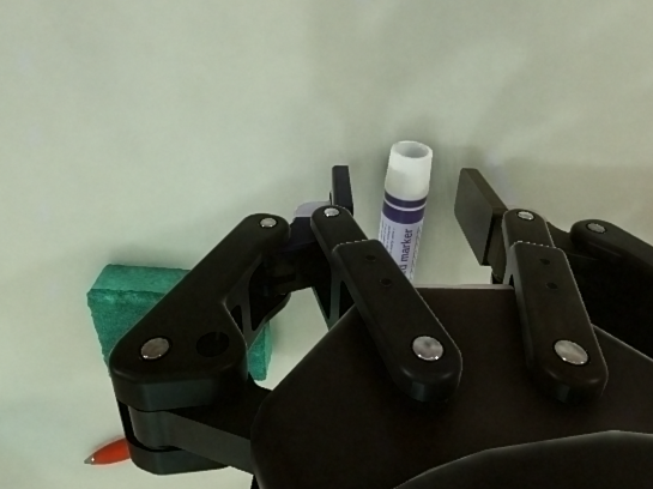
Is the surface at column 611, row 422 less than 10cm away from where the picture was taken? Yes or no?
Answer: yes
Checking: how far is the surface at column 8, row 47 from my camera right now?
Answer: 14.5cm
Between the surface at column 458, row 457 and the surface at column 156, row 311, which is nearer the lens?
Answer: the surface at column 458, row 457
